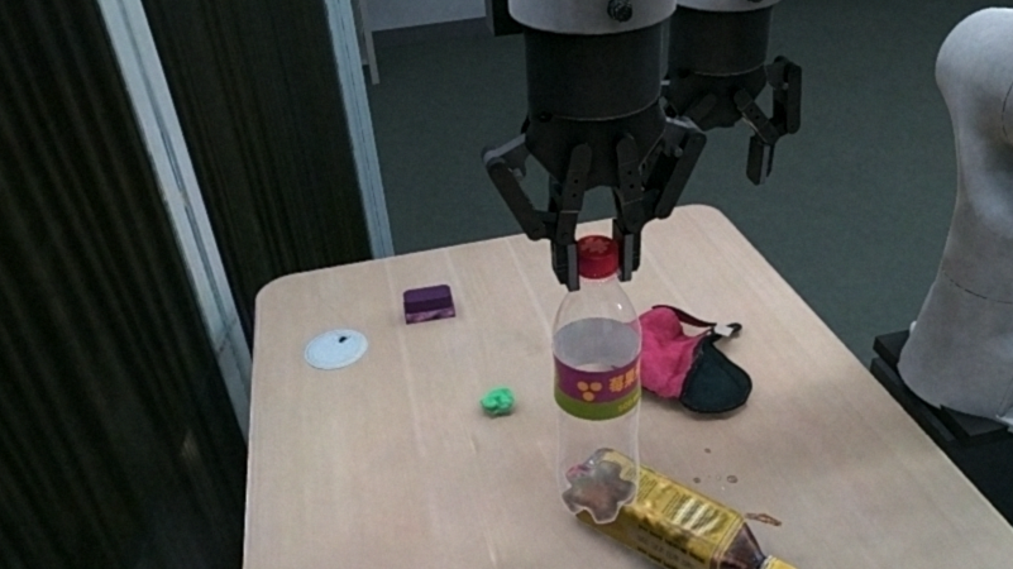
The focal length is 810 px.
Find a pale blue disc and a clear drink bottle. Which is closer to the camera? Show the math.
Pale blue disc: pixel (340, 343), depth ≈ 101.4 cm
Clear drink bottle: pixel (606, 425), depth ≈ 56.1 cm
Depths: 56.1 < 101.4
Closer to the camera: clear drink bottle
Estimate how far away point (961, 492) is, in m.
0.79
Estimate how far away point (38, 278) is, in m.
0.89
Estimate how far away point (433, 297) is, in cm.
103.4
